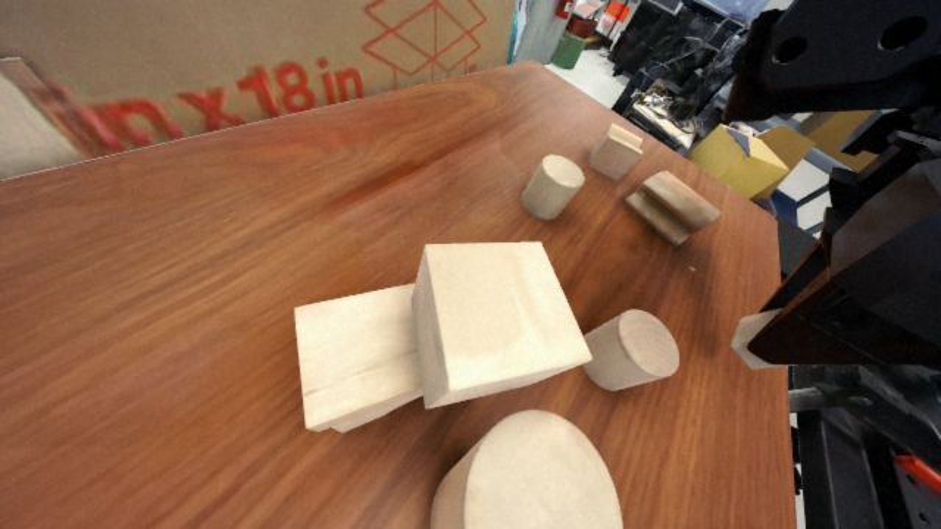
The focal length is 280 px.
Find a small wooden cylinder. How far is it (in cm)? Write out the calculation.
Pixel: (627, 347)
Edges: (618, 316), (637, 384)
Apparent size = sqrt((637 - 618)^2 + (384 - 316)^2) = 71 px
Real size ≈ 2.9 cm
Depth = focal length * real size / apparent size = 280 * 2.9 / 71 = 11.4 cm
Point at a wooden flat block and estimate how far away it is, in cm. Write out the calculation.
Pixel: (350, 343)
Edges: (353, 295), (365, 414)
Apparent size = sqrt((365 - 353)^2 + (414 - 295)^2) = 120 px
Real size ≈ 3.0 cm
Depth = focal length * real size / apparent size = 280 * 3.0 / 120 = 7.0 cm
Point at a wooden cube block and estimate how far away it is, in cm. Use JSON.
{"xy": [512, 335], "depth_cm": 5.2}
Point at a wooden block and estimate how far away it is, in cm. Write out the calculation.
Pixel: (677, 207)
Edges: (642, 182), (699, 231)
Apparent size = sqrt((699 - 642)^2 + (231 - 182)^2) = 75 px
Real size ≈ 5.2 cm
Depth = focal length * real size / apparent size = 280 * 5.2 / 75 = 19.4 cm
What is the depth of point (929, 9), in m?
0.061
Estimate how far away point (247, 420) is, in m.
0.089
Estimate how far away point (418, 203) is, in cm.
16.2
